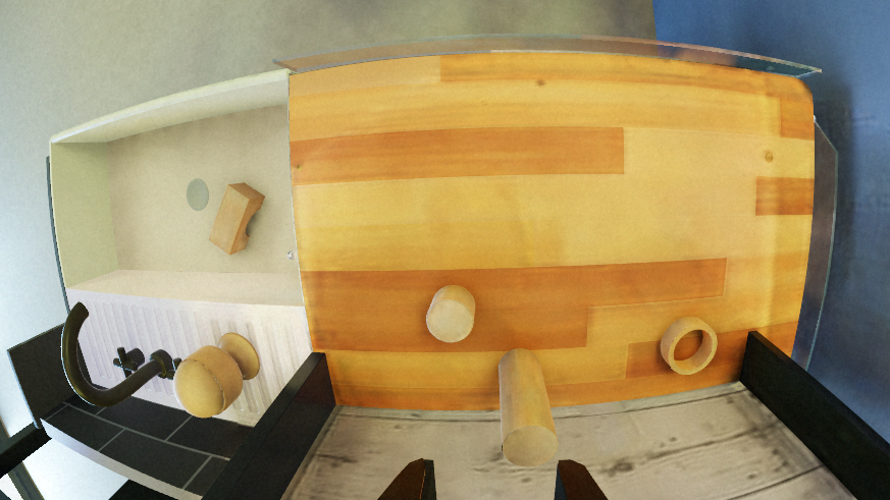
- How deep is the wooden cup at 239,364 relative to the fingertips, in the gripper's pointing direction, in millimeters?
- 113 mm
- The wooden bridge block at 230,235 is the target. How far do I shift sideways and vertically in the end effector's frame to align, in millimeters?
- left 242 mm, up 90 mm
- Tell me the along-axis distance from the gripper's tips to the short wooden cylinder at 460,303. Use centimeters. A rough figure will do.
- 10 cm
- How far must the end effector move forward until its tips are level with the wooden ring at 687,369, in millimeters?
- 118 mm
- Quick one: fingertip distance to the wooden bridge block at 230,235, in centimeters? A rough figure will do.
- 32 cm
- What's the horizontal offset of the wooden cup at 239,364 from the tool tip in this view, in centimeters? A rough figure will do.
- left 19 cm
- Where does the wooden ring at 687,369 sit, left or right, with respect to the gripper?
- right
